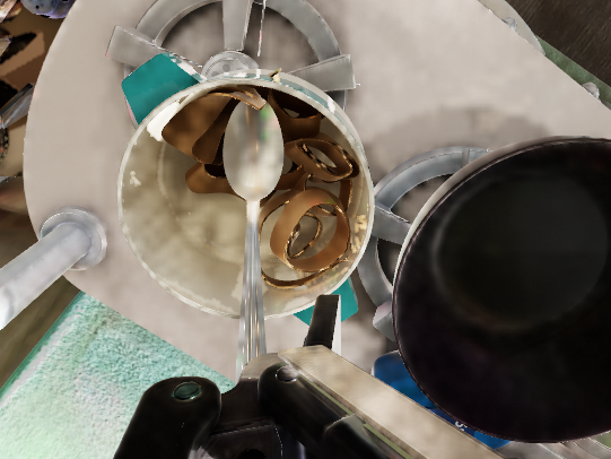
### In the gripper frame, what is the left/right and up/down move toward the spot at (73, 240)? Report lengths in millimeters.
218 to the left; 40 down

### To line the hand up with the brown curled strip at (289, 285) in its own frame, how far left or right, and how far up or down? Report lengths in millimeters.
79 to the left; 49 down

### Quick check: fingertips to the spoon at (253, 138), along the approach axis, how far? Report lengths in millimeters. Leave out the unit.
135

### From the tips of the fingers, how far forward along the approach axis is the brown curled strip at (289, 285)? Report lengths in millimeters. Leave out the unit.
128

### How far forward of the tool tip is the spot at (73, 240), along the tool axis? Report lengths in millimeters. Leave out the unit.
169

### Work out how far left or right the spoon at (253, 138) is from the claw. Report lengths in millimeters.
97 to the left

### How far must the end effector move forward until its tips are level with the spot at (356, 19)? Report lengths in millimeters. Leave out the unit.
190

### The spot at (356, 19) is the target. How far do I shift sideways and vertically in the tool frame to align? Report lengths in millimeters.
46 to the left; 91 up

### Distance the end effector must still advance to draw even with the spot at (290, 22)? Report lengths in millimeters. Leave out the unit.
188

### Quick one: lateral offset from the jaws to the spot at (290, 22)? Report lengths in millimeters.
84 to the left

